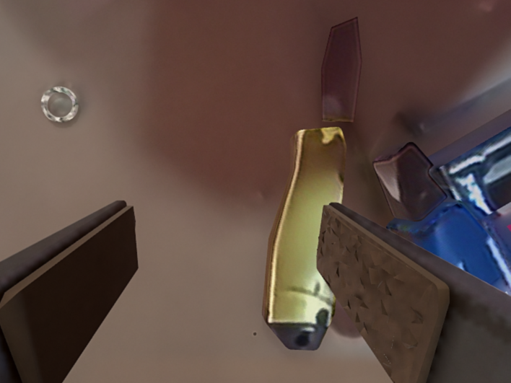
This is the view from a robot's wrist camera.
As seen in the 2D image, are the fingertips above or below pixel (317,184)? below
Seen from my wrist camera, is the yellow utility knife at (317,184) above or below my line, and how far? 0.8 centimeters up
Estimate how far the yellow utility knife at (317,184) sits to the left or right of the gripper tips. 5.4 centimeters to the right
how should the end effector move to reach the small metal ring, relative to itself 11.3 centimeters to the left, 6.0 centimeters up, 7.9 centimeters forward
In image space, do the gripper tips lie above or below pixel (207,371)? above
